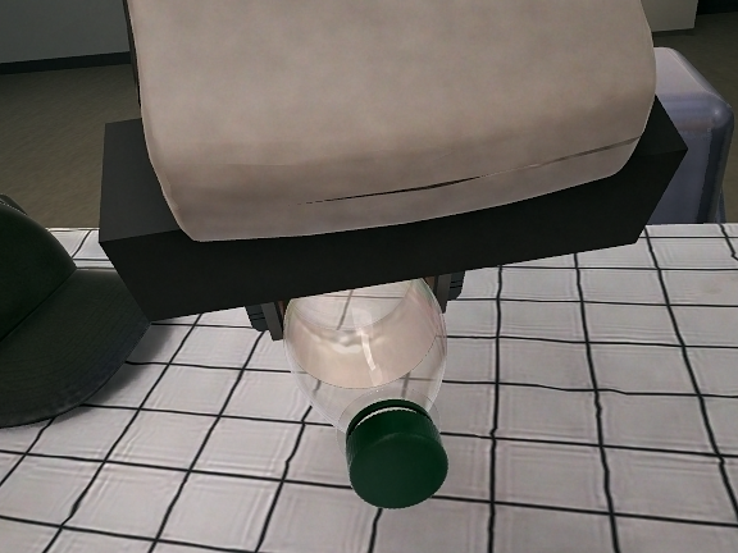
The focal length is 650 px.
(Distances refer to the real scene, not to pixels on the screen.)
How far from the point at <673, 302> is the point at <331, 67>?
=> 0.365 m
Work out which of the point at <331, 67> and the point at <631, 261> is closer to the camera.
=> The point at <331, 67>
distance camera the point at <655, 353>
=> 0.355 m
How far away from the viewer does the point at <673, 302> sit?
=> 0.391 m
what is distance of the point at <400, 87> to the camera
=> 0.076 m
